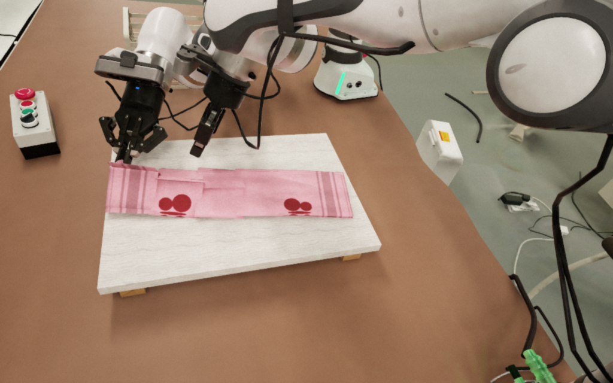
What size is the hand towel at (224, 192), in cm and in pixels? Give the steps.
Physical span ≈ 47.0 cm
Edges: (107, 186), (349, 200)
Span in pixels = sqrt((349 - 107)^2 + (200 - 186)^2) = 242 px
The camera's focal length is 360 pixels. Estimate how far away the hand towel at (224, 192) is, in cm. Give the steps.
Depth = focal length * physical span / span in pixels = 360 * 47.0 / 242 = 69.9 cm
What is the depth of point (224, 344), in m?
0.61
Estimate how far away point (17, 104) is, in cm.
84.8
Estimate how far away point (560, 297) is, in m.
1.70
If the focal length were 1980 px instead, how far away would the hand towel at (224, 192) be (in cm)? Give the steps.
Depth = focal length * physical span / span in pixels = 1980 * 47.0 / 242 = 384.5 cm
